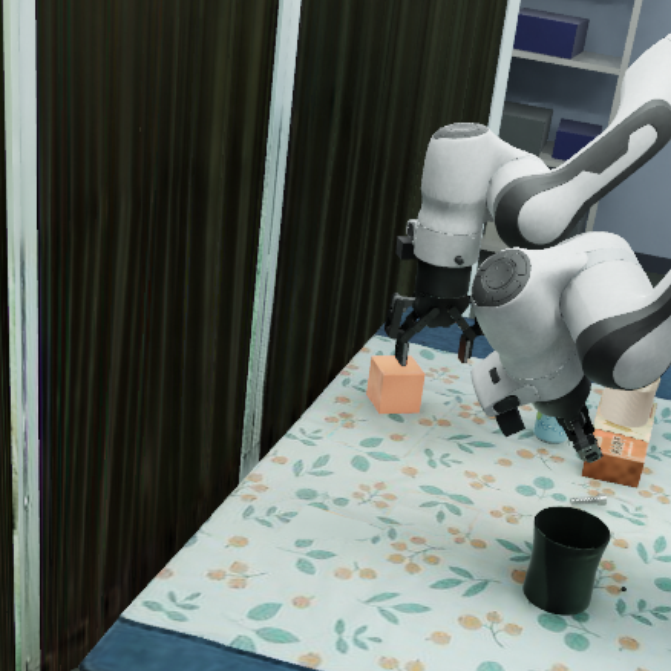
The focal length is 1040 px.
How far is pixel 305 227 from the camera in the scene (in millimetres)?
2084

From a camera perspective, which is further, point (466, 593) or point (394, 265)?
point (394, 265)

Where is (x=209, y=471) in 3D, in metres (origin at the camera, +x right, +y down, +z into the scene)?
(-0.258, 0.279, 2.159)

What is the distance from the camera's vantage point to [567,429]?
1224 millimetres

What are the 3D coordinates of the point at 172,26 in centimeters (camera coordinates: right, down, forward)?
(-25.8, -49.2, 172.1)

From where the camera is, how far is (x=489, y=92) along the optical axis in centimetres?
214.0

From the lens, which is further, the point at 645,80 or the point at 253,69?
the point at 253,69

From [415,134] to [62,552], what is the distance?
1047 millimetres

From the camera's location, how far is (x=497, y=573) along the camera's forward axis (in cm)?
124.6

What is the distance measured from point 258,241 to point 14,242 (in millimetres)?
543

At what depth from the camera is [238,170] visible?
1.935 metres

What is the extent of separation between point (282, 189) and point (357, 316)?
1.130 feet

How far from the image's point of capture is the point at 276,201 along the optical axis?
2.023 m

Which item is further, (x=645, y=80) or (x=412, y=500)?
(x=412, y=500)

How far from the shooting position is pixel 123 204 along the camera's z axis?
69.57 inches

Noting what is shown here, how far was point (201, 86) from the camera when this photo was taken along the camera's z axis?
180.8 centimetres

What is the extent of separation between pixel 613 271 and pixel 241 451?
4.321ft
